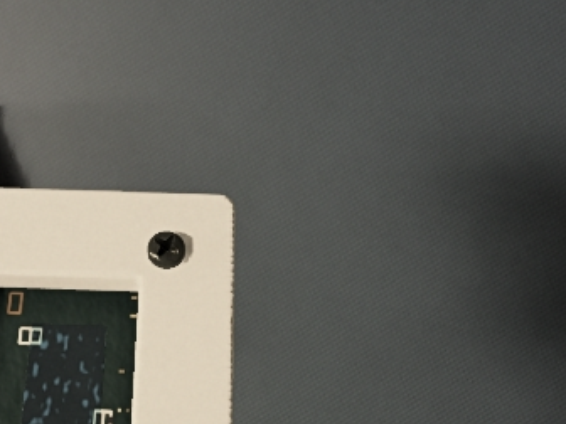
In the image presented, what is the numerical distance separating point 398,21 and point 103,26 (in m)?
0.06

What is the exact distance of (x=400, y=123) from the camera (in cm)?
21.8

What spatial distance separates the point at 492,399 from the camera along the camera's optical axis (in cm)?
22.5

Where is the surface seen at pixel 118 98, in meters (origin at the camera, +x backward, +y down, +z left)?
(-0.215, -0.024, 0.035)

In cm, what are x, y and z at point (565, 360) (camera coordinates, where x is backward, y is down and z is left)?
(-22.5, 3.2, -6.0)

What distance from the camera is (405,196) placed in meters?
0.22

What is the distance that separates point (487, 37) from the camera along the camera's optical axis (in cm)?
21.7

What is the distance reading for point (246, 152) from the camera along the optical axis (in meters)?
0.22

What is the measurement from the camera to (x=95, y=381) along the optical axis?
0.369ft

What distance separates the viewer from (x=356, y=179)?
0.718 ft

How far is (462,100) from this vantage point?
21.8 cm

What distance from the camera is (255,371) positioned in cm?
22.2

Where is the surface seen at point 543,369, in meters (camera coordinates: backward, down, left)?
(-0.225, 0.034, -0.055)
